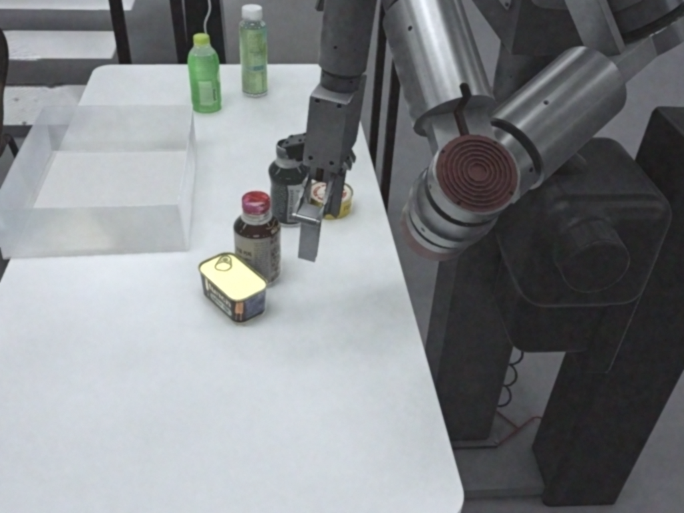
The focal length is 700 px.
(1) Any idea how wide the rectangular gold topped container is?
Solution: 0.07 m.
(2) Does the white capped green bottle at (249, 25) have a width larger than 0.04 m?
Solution: Yes.
(3) teleop here, will the green bottle at (209, 93) fit between the pads at 0.026 m open?
Solution: No.
(4) How long is the green bottle at (209, 93) physically?
Solution: 0.14 m.
(5) How far does the white bin lie from the point of view of this shot?
Solution: 1.27 m.
(6) Which sits in front relative to the camera, the green bottle at (209, 93) or the rectangular gold topped container?
Solution: The rectangular gold topped container.
(7) Roughly how long would you say the white capped green bottle at (249, 25) is?
Solution: 0.16 m.
